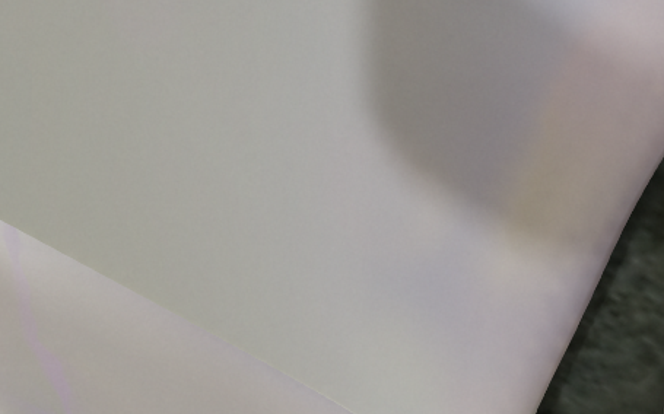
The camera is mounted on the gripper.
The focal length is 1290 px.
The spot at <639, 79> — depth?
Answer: 5.5 inches
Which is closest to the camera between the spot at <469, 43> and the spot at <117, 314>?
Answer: the spot at <469, 43>
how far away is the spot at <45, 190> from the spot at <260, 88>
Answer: 2.7 inches
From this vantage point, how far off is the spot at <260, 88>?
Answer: 6.9 inches
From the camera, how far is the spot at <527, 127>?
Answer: 6.0 inches
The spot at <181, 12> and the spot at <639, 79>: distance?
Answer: 2.5 inches
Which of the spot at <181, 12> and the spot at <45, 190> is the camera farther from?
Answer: the spot at <45, 190>
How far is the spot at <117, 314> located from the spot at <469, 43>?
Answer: 5.6 inches
